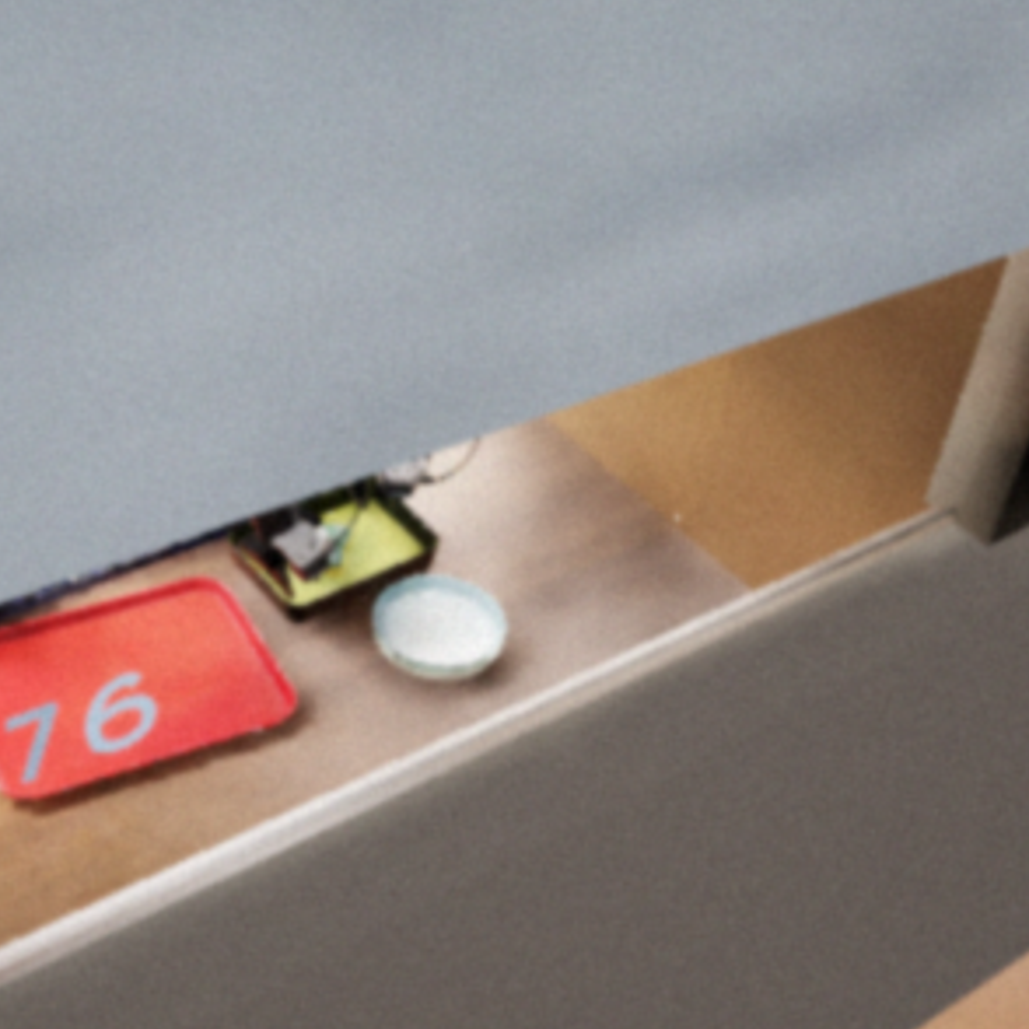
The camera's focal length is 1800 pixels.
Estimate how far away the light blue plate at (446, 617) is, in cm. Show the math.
Actual size ≈ 17.8 cm
Edges: (375, 621), (503, 621)
Apparent size = 503 - 375 = 128 px
Distance = focal length * actual size / apparent size = 1800 * 17.8 / 128 = 250.3 cm
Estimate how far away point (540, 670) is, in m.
2.466
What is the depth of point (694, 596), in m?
2.610
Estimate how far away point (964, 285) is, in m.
2.119
